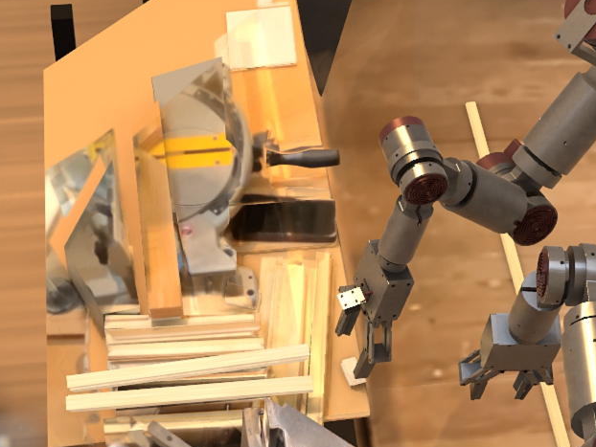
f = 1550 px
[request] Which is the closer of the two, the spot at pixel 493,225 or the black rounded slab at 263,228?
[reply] spot at pixel 493,225
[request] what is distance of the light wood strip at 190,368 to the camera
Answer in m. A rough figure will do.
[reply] 2.2
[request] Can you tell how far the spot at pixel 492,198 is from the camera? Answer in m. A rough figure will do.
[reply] 2.1
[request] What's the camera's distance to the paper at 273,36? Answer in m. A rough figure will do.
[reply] 2.8
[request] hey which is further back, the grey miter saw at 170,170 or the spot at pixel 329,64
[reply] spot at pixel 329,64
